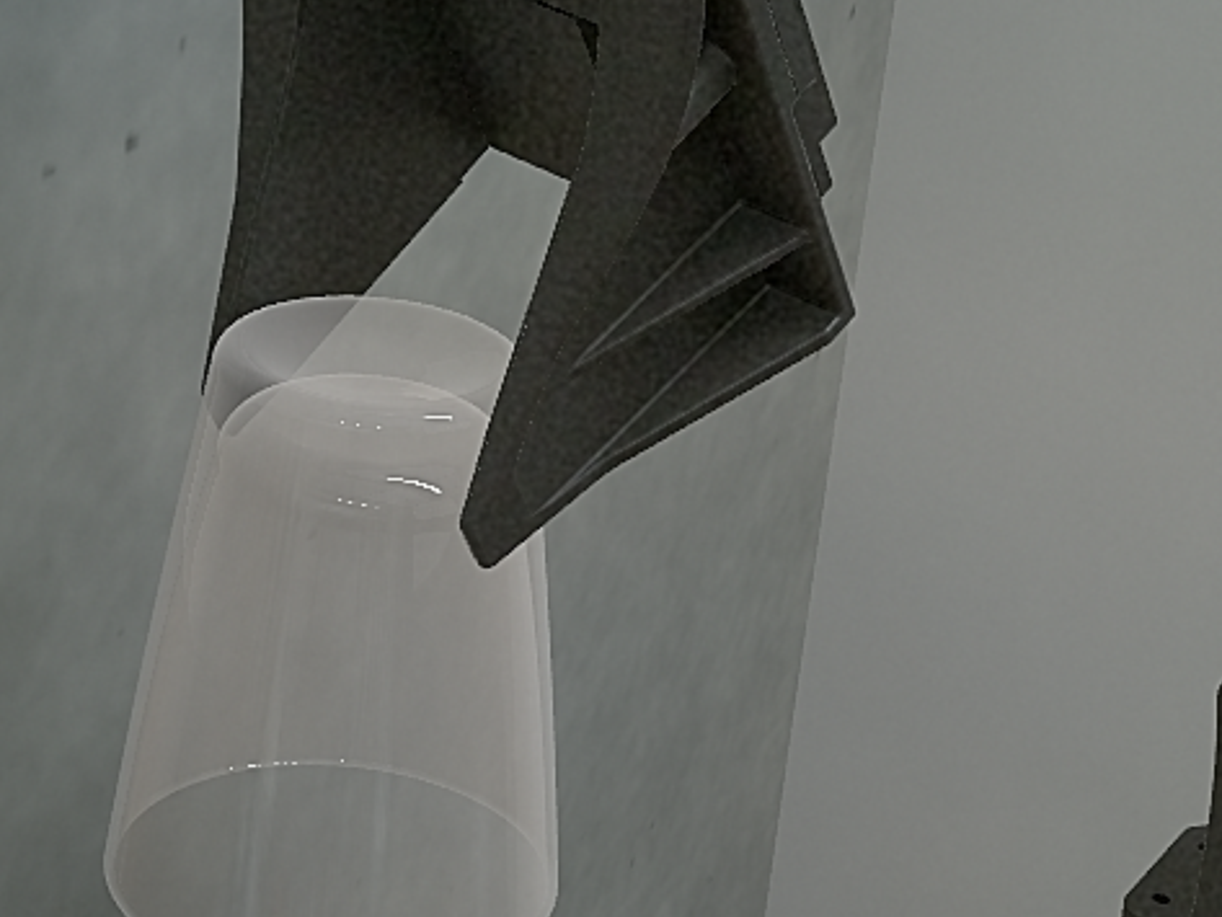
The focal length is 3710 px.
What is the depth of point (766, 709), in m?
1.94
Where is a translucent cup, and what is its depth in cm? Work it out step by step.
Location: (321, 621)
Edges: (145, 645), (549, 645)
Size in pixels = 549 - 145 = 404 px
True size: about 7.1 cm
Depth = focal length * true size / size in pixels = 3710 * 7.1 / 404 = 65.2 cm
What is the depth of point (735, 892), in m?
1.98
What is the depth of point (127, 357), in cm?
130.5
